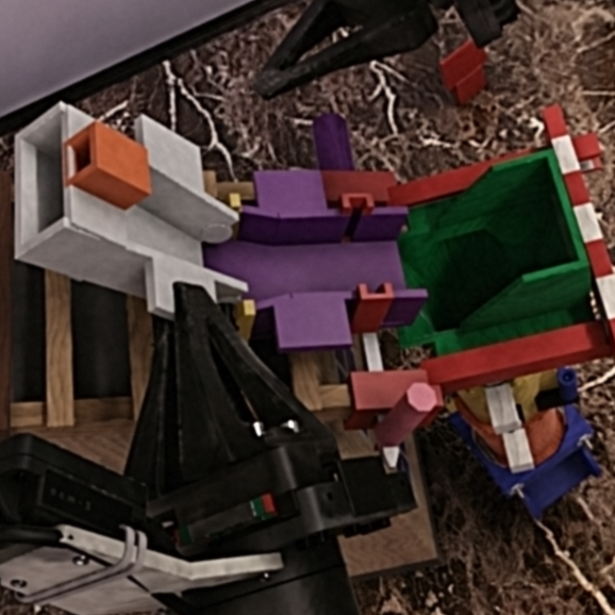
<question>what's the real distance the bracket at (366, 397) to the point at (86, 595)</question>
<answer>16.0 cm</answer>
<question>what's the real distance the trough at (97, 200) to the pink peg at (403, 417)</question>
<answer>14.5 cm</answer>
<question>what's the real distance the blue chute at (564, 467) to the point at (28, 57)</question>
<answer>70.8 cm</answer>
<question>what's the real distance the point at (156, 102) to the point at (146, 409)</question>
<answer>68.9 cm</answer>
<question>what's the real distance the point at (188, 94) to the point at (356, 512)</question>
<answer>73.4 cm</answer>
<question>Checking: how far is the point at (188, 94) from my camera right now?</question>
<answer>96.6 cm</answer>
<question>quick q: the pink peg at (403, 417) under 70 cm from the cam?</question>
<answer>yes</answer>
